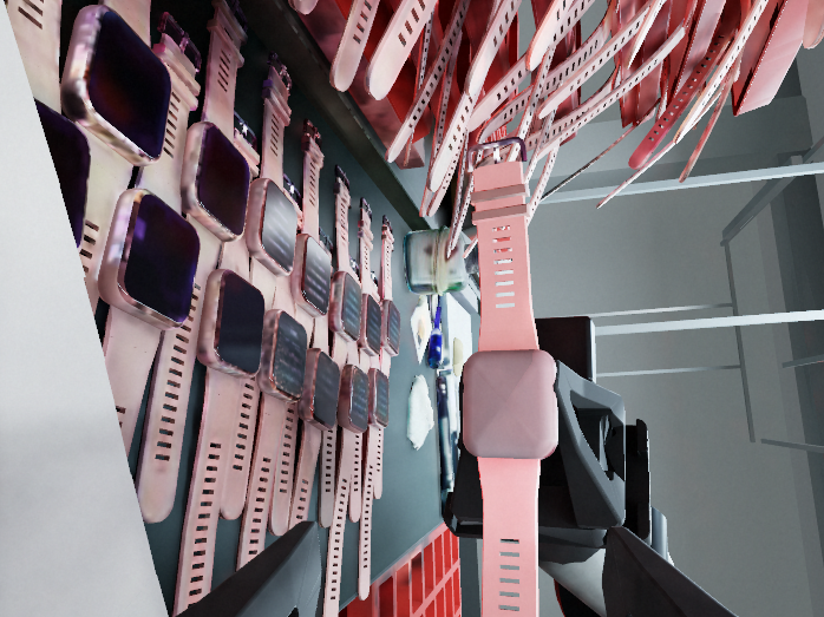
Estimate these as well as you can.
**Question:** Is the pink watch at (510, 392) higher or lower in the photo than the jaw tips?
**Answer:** higher

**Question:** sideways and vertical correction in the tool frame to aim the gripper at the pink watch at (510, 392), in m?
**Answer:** 0.019 metres right, then 0.028 metres down

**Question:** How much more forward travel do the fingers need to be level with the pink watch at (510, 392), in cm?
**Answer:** 11.5 centimetres

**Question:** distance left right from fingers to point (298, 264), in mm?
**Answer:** 92 millimetres left

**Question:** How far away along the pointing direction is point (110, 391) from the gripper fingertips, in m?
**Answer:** 0.069 metres

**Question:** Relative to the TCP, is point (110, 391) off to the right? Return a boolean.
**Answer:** false

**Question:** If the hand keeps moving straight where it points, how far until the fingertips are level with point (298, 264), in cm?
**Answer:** 22.3 centimetres

